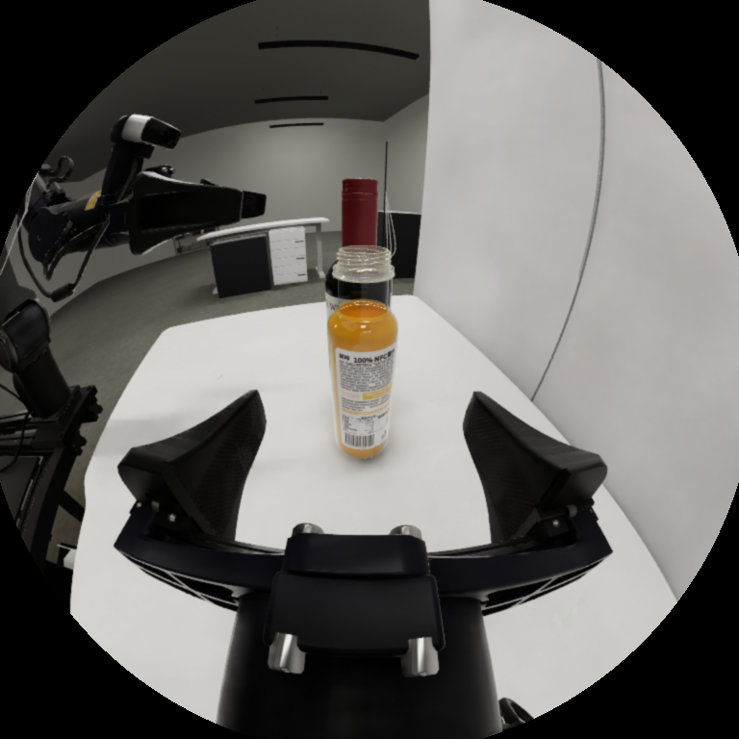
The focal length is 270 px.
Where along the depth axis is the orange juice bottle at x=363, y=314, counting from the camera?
Approximately 169 millimeters
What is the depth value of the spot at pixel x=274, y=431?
Approximately 271 millimeters
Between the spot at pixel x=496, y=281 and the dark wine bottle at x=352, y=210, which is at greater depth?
The spot at pixel x=496, y=281
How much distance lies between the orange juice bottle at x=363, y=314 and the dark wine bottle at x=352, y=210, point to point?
Approximately 90 millimeters
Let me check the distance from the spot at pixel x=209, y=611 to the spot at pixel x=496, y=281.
Approximately 500 millimeters
